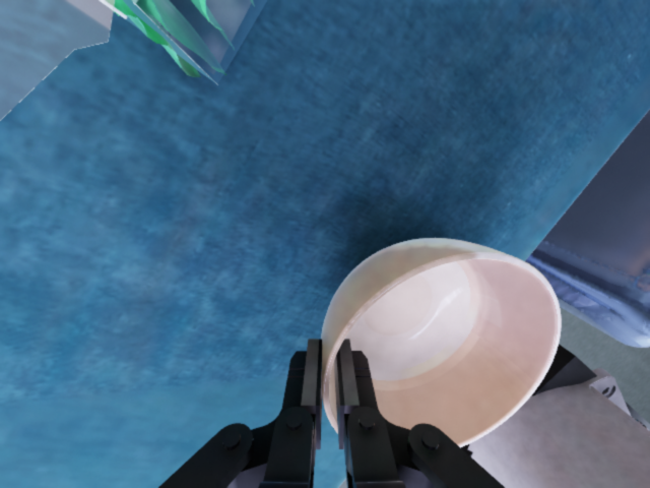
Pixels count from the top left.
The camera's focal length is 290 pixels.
(1) How far would I have to move to get from pixel (452, 135) to pixel (4, 126) in a straight line? Answer in inches.
Solution: 8.6 inches
(2) Is pixel (101, 360) farther from the camera than pixel (5, 300), or is it the other way around?
Solution: pixel (101, 360)
(3) Depth reading at pixel (114, 225)? Answer in inches.
Solution: 5.9 inches
(4) Depth comparison between pixel (452, 135) and pixel (4, 126): which is farther?
Solution: pixel (452, 135)
(5) What's the depth of pixel (302, 376) in this frame? Answer in inches.
Solution: 4.6 inches
(6) How far from the camera would you say pixel (69, 273) is? Answer in inches.
Solution: 6.0 inches
